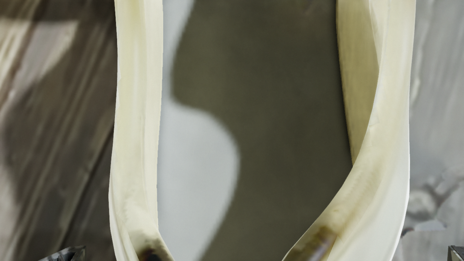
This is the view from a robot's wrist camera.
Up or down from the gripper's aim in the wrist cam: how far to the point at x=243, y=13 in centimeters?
up 7.2
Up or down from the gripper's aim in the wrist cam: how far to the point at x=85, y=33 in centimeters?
up 6.2
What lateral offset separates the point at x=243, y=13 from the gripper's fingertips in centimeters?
left 0.5
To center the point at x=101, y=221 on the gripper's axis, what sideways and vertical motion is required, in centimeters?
left 6.3, then down 1.0
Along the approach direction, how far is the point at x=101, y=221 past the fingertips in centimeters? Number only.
4.5
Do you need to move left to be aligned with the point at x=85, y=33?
yes
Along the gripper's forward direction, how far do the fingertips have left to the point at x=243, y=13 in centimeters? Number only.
5.9
